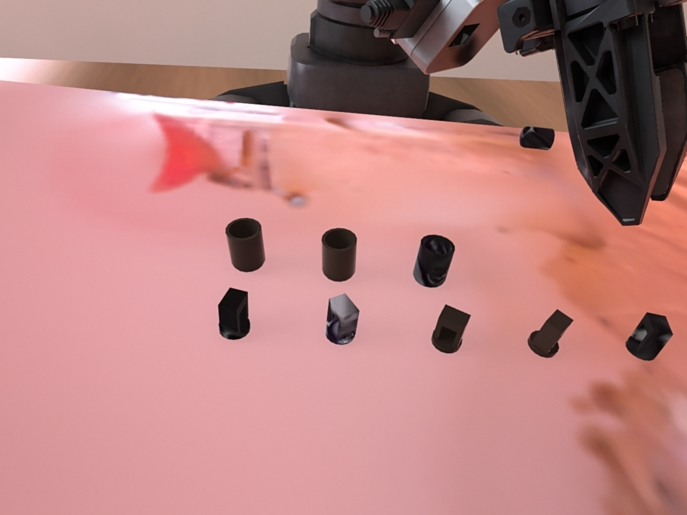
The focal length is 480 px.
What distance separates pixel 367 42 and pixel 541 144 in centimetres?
17.8

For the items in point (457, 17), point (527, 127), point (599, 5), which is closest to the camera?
point (599, 5)

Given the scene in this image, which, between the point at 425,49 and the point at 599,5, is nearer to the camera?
the point at 599,5

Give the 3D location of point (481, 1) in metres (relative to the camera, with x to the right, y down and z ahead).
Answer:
(0.055, -0.102, 0.193)

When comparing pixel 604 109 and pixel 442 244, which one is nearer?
pixel 604 109

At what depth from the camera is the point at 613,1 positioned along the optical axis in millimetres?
151

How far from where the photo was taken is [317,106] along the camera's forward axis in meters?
0.431

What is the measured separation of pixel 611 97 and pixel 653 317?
86mm

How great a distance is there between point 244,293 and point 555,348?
0.397 feet

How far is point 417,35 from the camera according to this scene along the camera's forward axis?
0.214 metres

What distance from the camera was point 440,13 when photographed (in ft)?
0.667

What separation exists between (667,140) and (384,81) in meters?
0.271

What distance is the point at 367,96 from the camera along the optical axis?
427 mm

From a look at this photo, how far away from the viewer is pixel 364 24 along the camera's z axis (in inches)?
15.92

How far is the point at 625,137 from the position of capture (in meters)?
0.164

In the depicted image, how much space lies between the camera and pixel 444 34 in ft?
0.673

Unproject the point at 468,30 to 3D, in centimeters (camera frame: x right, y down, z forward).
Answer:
(6.1, -11.1, 23.5)

